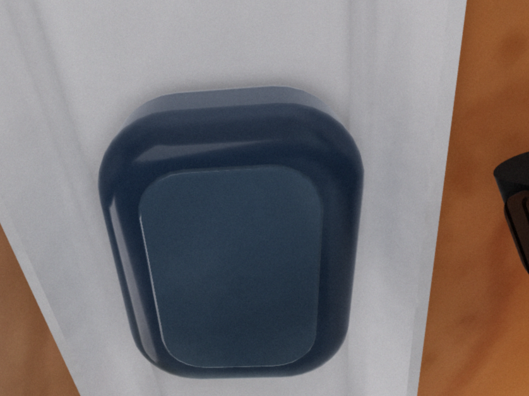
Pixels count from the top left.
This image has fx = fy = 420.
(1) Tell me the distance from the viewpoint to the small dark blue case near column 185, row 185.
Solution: It's 2.7 inches away.
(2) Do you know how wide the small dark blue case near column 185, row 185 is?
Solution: Maybe 1.8 inches.
